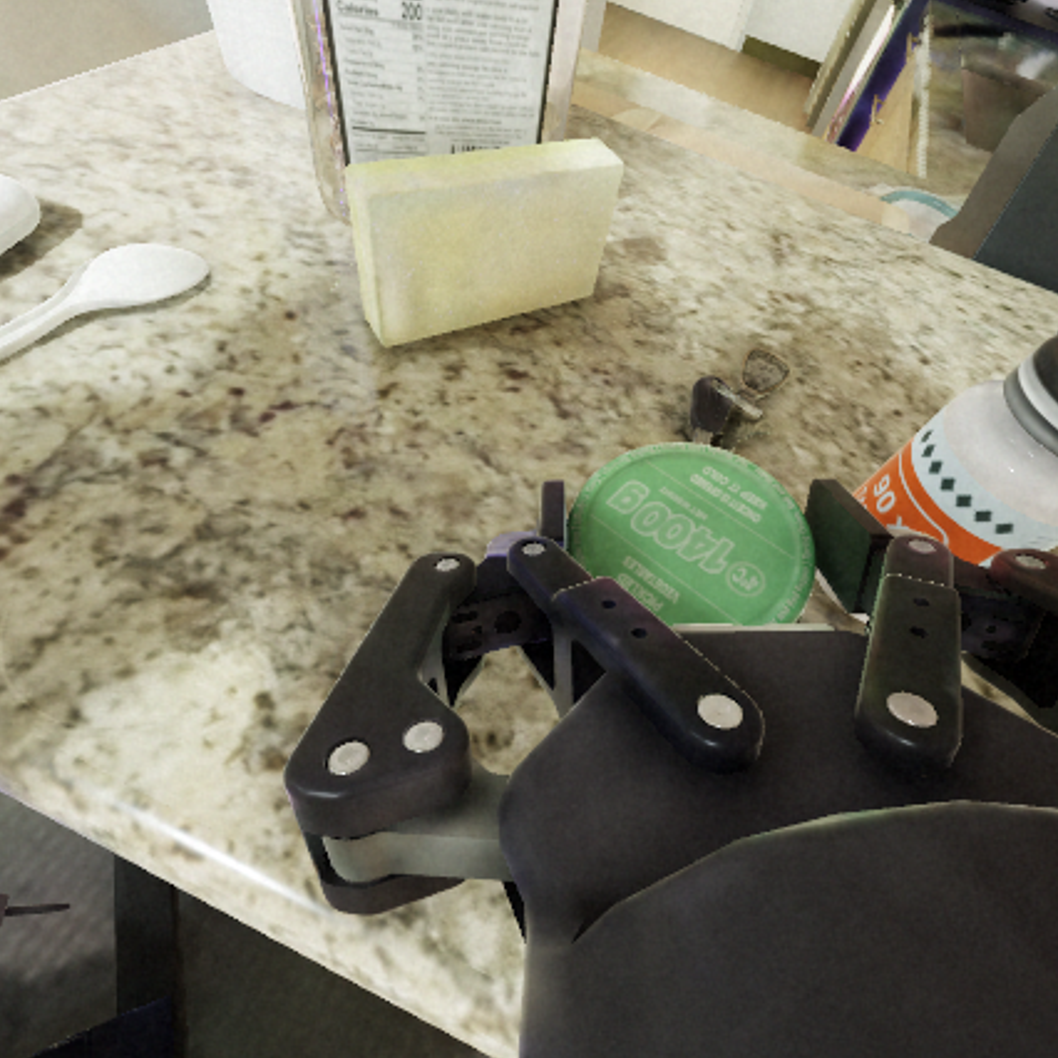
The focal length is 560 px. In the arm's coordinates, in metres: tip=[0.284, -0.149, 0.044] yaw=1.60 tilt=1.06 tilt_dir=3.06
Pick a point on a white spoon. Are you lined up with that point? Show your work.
White spoon: pixel (108, 276)
Where the gripper would land if it went straight down: (639, 567)
Gap right in the picture ≈ -0.218 m
Gap up in the picture ≈ 0.101 m
Picture right, in the arm's axes = (cos(yaw), sin(yaw)) = (cos(1.60), sin(1.60)) = (-0.029, 1.000)
Picture up, in the arm's axes = (-sin(yaw), cos(yaw)) = (-1.000, -0.029)
Move = gap right * picture right + gap up * picture up = -0.218 * (-0.029, 1.000) + 0.101 * (-1.000, -0.029) = (-0.095, -0.221) m
Goal = tip + move = (0.284, -0.149) + (-0.095, -0.221) = (0.189, -0.370) m
Distance to move = sqrt((-0.095)^2 + (-0.221)^2) = 0.241 m
Lined up (within 0.02 m)? 0.241 >= 0.02, so no
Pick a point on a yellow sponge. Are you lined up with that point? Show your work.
Yellow sponge: pixel (517, 214)
Where the gripper would land if it went straight down: (639, 567)
Gap right in the picture ≈ -0.059 m
Gap up in the picture ≈ 0.131 m
Picture right, in the arm's axes = (cos(yaw), sin(yaw)) = (cos(1.60), sin(1.60)) = (-0.029, 1.000)
Picture up, in the arm's axes = (-sin(yaw), cos(yaw)) = (-1.000, -0.029)
Move = gap right * picture right + gap up * picture up = -0.059 * (-0.029, 1.000) + 0.131 * (-1.000, -0.029) = (-0.129, -0.063) m
Goal = tip + move = (0.284, -0.149) + (-0.129, -0.063) = (0.155, -0.212) m
Distance to move = sqrt((-0.129)^2 + (-0.063)^2) = 0.144 m
Lined up (within 0.02 m)? 0.144 >= 0.02, so no
